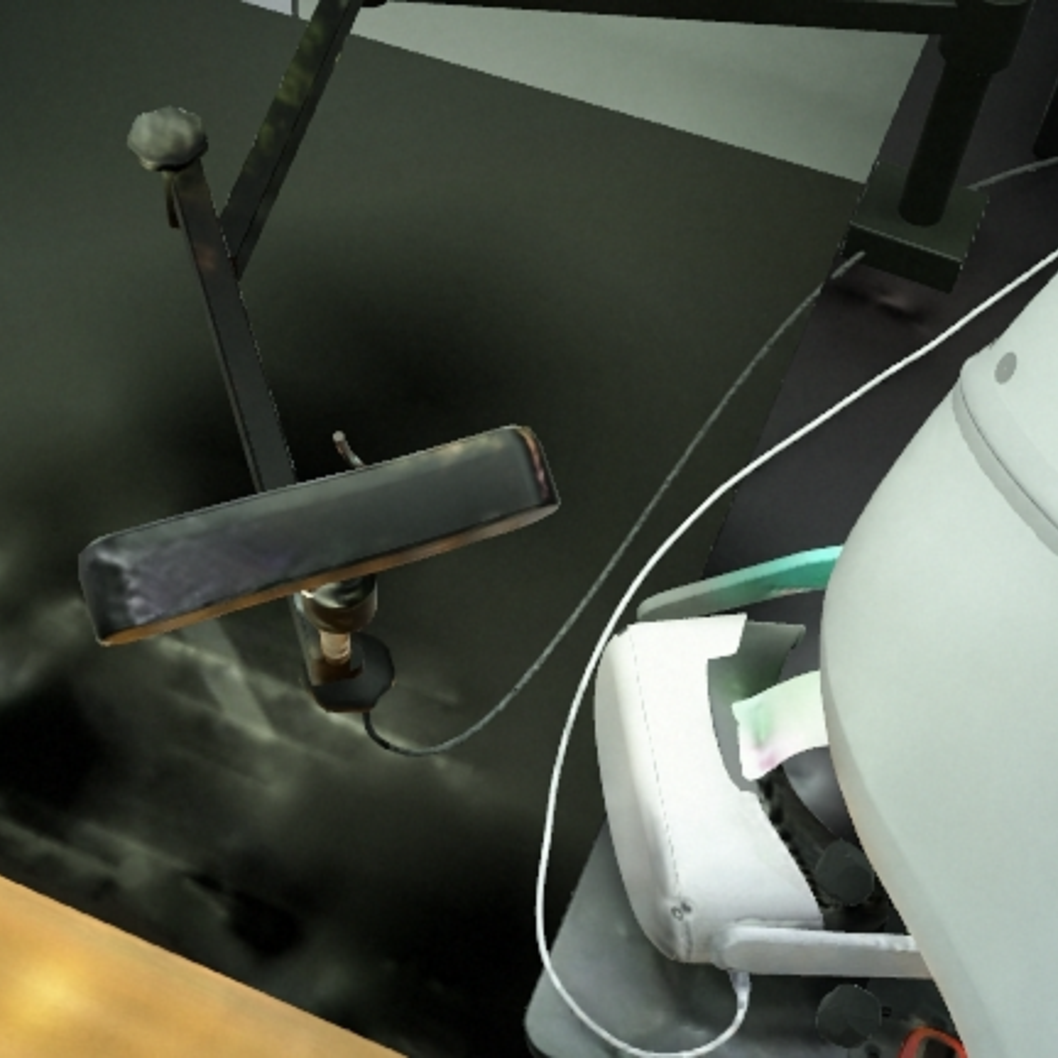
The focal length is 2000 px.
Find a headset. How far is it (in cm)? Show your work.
Pixel: (709, 745)
Edge pixels: (703, 580), (786, 974)
Apparent size = √((786 − 703)² + (974 − 580)²) = 403 px
Real size ≈ 19.7 cm
Depth = focal length × real size ÷ apparent size = 2000 × 19.7 ÷ 403 = 97.8 cm
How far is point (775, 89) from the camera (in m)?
2.244
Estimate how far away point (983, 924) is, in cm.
36.7
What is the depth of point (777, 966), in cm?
91.4
